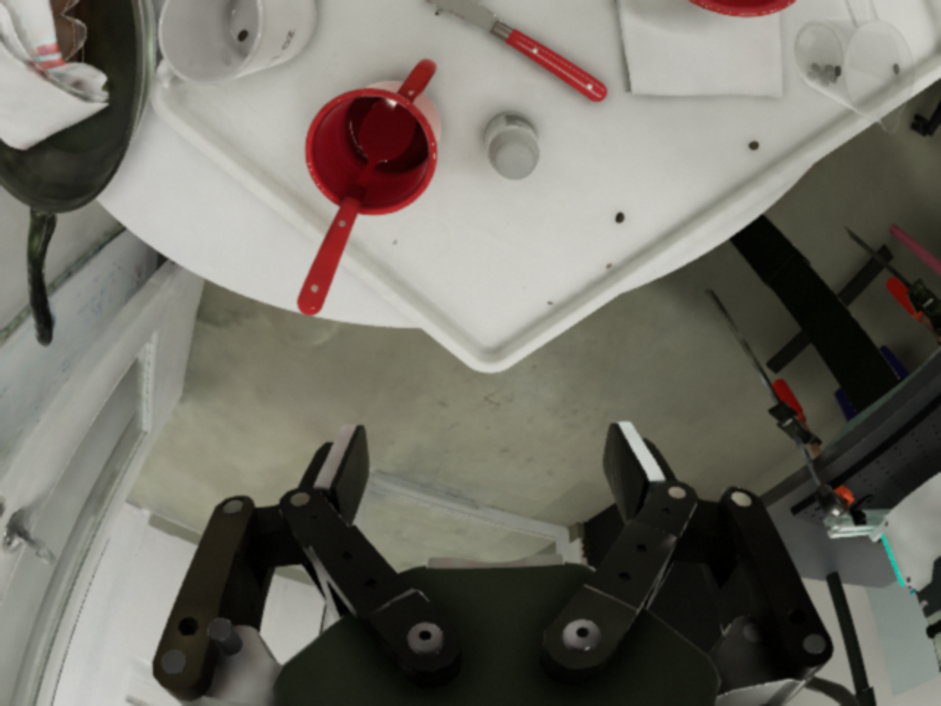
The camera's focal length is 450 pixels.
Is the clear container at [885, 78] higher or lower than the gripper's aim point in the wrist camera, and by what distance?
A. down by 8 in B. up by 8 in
B. up by 8 in
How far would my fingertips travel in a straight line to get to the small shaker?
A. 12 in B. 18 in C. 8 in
C. 8 in
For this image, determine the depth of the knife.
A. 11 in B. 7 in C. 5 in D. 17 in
A. 11 in
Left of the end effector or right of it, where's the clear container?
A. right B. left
A. right
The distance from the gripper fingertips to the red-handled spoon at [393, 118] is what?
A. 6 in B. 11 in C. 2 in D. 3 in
B. 11 in
